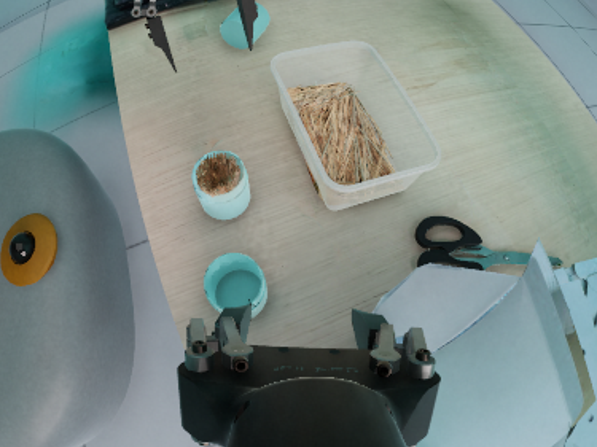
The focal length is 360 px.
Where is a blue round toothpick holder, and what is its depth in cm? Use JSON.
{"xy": [212, 206], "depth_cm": 32.7}
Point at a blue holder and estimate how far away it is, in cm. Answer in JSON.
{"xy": [234, 274], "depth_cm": 34.1}
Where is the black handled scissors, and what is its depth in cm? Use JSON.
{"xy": [479, 263], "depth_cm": 34.4}
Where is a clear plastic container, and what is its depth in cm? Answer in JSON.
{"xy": [382, 96], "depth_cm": 35.8}
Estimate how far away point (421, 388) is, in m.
0.108
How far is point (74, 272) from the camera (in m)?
0.390
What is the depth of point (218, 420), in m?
0.102
